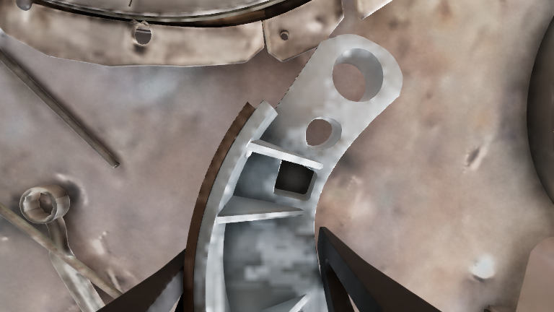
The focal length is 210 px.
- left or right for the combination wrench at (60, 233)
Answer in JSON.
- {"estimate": "left"}
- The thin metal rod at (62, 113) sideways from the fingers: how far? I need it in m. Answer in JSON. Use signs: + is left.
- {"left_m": 0.138}
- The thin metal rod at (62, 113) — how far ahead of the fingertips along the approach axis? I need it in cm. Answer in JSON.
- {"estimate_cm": 6.6}
